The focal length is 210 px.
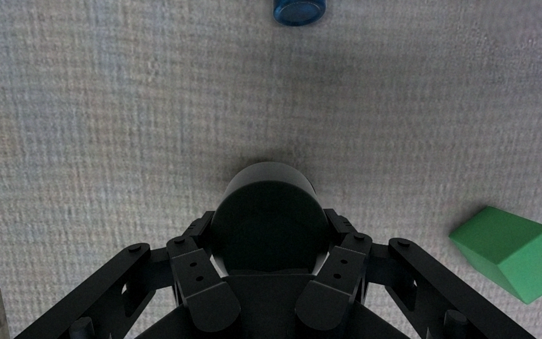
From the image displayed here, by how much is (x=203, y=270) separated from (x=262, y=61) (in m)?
0.176

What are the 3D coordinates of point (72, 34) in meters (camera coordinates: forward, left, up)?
(0.184, 0.171, 0.116)

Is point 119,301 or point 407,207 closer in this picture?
point 119,301

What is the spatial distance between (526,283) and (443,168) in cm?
11.0

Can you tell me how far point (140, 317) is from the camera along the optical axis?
23.6 centimetres

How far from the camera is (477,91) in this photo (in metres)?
0.198

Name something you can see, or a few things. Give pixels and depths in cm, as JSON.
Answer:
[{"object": "green cube block", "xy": [491, 244], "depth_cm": 18.9}]

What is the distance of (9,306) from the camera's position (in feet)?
0.757

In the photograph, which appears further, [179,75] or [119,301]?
[179,75]

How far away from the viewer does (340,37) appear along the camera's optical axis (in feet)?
0.616

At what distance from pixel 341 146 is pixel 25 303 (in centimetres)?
37.3

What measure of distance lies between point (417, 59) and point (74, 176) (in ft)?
1.111

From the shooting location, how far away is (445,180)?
21.3 cm

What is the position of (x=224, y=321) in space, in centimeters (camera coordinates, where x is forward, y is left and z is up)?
(5.2, 1.1, -3.7)

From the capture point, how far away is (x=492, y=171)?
0.212 m

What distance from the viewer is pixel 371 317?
0.062 metres

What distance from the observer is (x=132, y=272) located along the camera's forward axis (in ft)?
0.287

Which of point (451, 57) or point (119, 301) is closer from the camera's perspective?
point (119, 301)
